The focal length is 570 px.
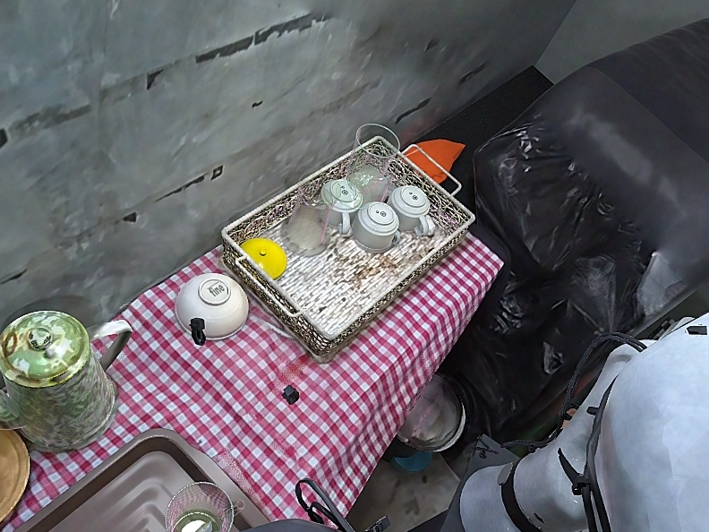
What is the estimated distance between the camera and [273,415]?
2.732ft

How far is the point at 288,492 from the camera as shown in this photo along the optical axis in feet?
2.600

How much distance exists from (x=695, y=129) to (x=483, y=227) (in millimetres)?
415

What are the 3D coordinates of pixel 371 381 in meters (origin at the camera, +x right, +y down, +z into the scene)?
(0.028, 0.186, 0.902)

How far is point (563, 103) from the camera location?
3.508 feet

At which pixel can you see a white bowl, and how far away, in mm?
[220, 298], 863 mm

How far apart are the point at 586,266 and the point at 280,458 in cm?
67.0

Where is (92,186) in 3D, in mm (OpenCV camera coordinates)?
(-294, -88, 646)

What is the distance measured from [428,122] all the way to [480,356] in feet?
1.925

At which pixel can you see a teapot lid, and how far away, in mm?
(38, 351), 631 mm

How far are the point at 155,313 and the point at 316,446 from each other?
321 mm

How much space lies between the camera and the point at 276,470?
0.802m

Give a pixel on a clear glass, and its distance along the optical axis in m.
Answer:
[357,193], 1.014 m

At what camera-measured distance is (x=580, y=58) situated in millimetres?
1705

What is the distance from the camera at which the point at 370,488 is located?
155.0cm

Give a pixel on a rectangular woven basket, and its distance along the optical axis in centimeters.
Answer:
(352,271), 101.0 centimeters

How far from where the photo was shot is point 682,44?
4.003 feet

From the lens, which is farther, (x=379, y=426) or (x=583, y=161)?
(x=583, y=161)

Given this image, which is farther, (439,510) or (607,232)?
(439,510)

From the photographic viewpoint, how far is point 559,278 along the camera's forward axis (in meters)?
1.123

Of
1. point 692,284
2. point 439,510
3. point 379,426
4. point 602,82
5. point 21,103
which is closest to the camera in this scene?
point 21,103

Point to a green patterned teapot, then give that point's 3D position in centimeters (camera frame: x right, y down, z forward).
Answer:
(75, 411), at (-34.5, 18.0, 70.0)
